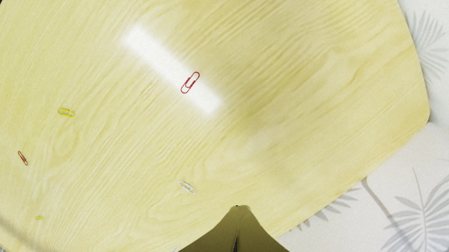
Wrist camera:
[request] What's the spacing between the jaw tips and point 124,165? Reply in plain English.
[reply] Right now, point 124,165 is 8.7 inches from the gripper tips.
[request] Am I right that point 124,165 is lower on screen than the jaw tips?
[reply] No.
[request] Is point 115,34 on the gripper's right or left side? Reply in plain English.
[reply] With respect to the fingers, point 115,34 is located on the left.
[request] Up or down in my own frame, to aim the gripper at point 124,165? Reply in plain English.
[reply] In the end effector's frame, pointing straight at point 124,165 requires the gripper to move down.
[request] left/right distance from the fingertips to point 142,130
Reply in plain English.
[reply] With respect to the gripper tips, the lateral displacement of point 142,130 is 4.8 inches left.
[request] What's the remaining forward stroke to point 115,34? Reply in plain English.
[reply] The approach-axis offset between the TCP and point 115,34 is 5.0 inches.
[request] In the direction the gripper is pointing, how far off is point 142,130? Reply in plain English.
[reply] The forward offset of point 142,130 from the gripper's fingertips along the tool axis is 5.8 inches.
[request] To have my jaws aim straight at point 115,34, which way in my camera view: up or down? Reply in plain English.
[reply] In the camera picture, the jaws need to travel toward point 115,34 by going up.
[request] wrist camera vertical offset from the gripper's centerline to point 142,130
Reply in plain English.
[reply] Viewed through the wrist-mounted camera, point 142,130 is displaced vertically from the gripper's boresight by 0.2 inches up.
